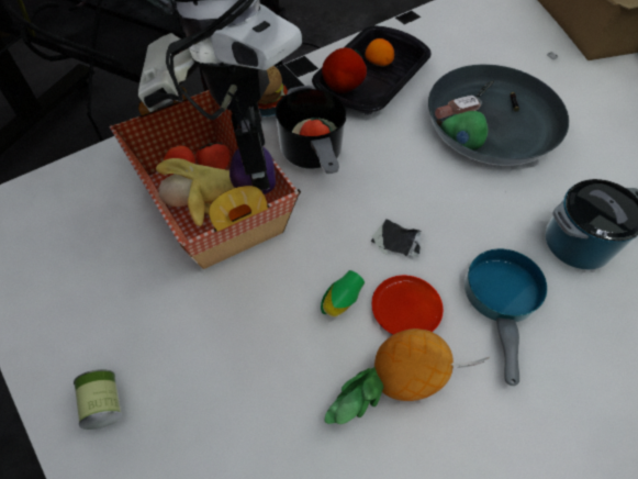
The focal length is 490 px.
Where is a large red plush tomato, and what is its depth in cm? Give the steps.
Pixel: (350, 62)
Opposite edges: (324, 80), (363, 60)
Span in the image = √((363 − 324)² + (80 − 60)²) = 44 px
Physical span ≈ 7.8 cm
Depth = focal length × physical span ÷ span in the image = 490 × 7.8 ÷ 44 = 86.9 cm
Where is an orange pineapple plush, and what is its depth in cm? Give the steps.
Pixel: (423, 361)
Opposite edges: (325, 421), (446, 343)
Span in the image = √((446 − 325)² + (421 − 343)²) = 144 px
Physical span ≈ 17.8 cm
Depth = focal length × physical span ÷ span in the image = 490 × 17.8 ÷ 144 = 60.6 cm
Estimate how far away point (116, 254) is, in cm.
73.9
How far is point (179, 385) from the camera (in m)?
0.639
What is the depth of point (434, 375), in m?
0.581
